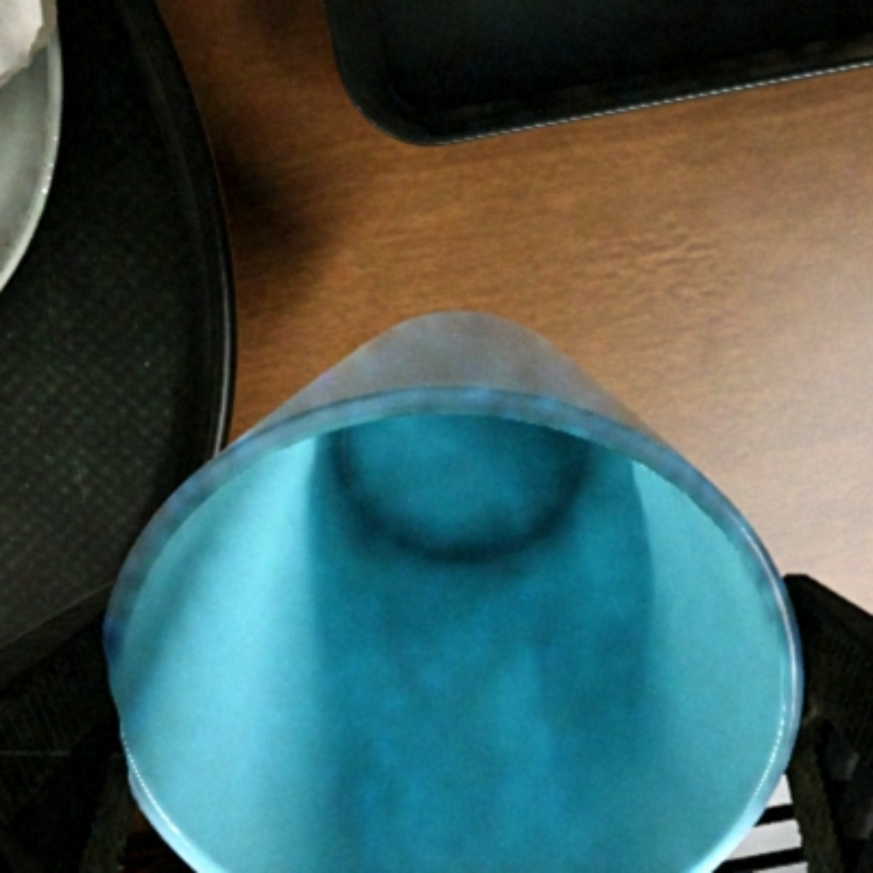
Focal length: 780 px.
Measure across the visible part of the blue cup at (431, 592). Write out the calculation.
True span ≈ 6.9 cm
Endpoints: (111, 592), (787, 592)
Span in the image = 787 - 111 = 676 px
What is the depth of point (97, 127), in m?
0.212
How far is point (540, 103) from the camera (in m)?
0.200
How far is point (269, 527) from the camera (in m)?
0.127
